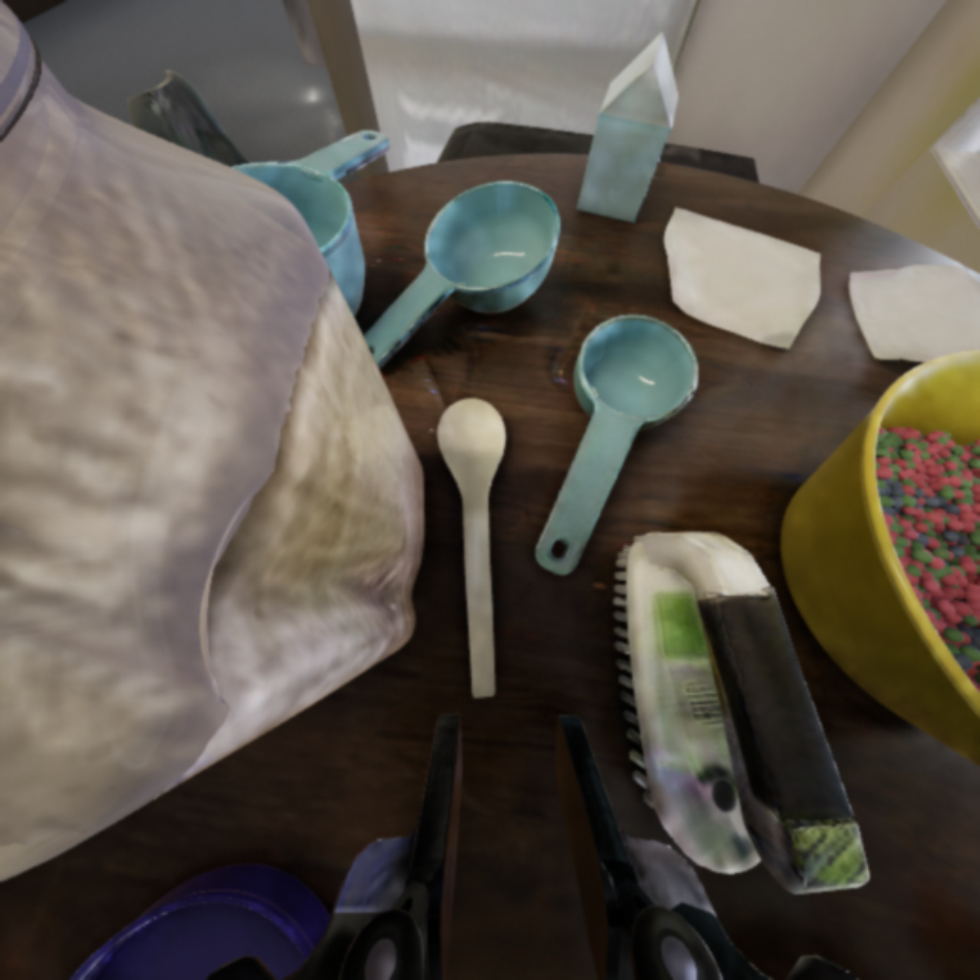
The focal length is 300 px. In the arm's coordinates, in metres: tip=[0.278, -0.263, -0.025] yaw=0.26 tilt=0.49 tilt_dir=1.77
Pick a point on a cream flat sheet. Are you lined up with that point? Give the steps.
Cream flat sheet: pixel (714, 256)
Going straight down, the gripper lands at: (500, 696)
Offset right in the image ≈ 0.174 m
Offset up in the image ≈ 0.294 m
Image right, in the arm's axes = (cos(yaw), sin(yaw)) = (cos(0.26), sin(0.26)) = (0.966, 0.257)
Image up, in the arm's axes = (-sin(yaw), cos(yaw)) = (-0.257, 0.966)
Move = offset right × image right + offset up × image up = 0.174 × (0.966, 0.257) + 0.294 × (-0.257, 0.966) = (0.093, 0.329) m
Target = tip + move = (0.278, -0.263) + (0.093, 0.329) = (0.371, 0.066) m
Length of the move = √(0.093² + 0.329²) = 0.342 m
Lined up (within 0.02 m)? 0.342 ≥ 0.02, so no
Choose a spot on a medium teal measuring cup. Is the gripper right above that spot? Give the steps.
Medium teal measuring cup: pixel (478, 245)
Going straight down, the gripper lands at: (500, 696)
Offset right in the image ≈ -0.011 m
Offset up in the image ≈ 0.276 m
Image right, in the arm's axes = (cos(yaw), sin(yaw)) = (cos(0.26), sin(0.26)) = (0.966, 0.257)
Image up, in the arm's axes = (-sin(yaw), cos(yaw)) = (-0.257, 0.966)
Move = offset right × image right + offset up × image up = -0.011 × (0.966, 0.257) + 0.276 × (-0.257, 0.966) = (-0.082, 0.264) m
Target = tip + move = (0.278, -0.263) + (-0.082, 0.264) = (0.196, 0.001) m
Length of the move = √((-0.082)² + 0.264²) = 0.276 m
Lined up (within 0.02 m)? 0.276 ≥ 0.02, so no
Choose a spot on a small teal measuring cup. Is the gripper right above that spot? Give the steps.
Small teal measuring cup: pixel (631, 372)
Going straight down, the gripper lands at: (500, 696)
Offset right in the image ≈ 0.084 m
Offset up in the image ≈ 0.171 m
Image right, in the arm's axes = (cos(yaw), sin(yaw)) = (cos(0.26), sin(0.26)) = (0.966, 0.257)
Image up, in the arm's axes = (-sin(yaw), cos(yaw)) = (-0.257, 0.966)
Move = offset right × image right + offset up × image up = 0.084 × (0.966, 0.257) + 0.171 × (-0.257, 0.966) = (0.037, 0.187) m
Target = tip + move = (0.278, -0.263) + (0.037, 0.187) = (0.315, -0.076) m
Length of the move = √(0.037² + 0.187²) = 0.191 m
Lined up (within 0.02 m)? 0.191 ≥ 0.02, so no
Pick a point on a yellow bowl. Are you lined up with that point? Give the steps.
Yellow bowl: pixel (875, 636)
Going straight down, the gripper lands at: (500, 696)
Offset right in the image ≈ 0.124 m
Offset up in the image ≈ 0.028 m
Image right, in the arm's axes = (cos(yaw), sin(yaw)) = (cos(0.26), sin(0.26)) = (0.966, 0.257)
Image up, in the arm's axes = (-sin(yaw), cos(yaw)) = (-0.257, 0.966)
Move = offset right × image right + offset up × image up = 0.124 × (0.966, 0.257) + 0.028 × (-0.257, 0.966) = (0.113, 0.059) m
Target = tip + move = (0.278, -0.263) + (0.113, 0.059) = (0.391, -0.204) m
Length of the move = √(0.113² + 0.059²) = 0.127 m
Lined up (within 0.02 m)? 0.127 ≥ 0.02, so no
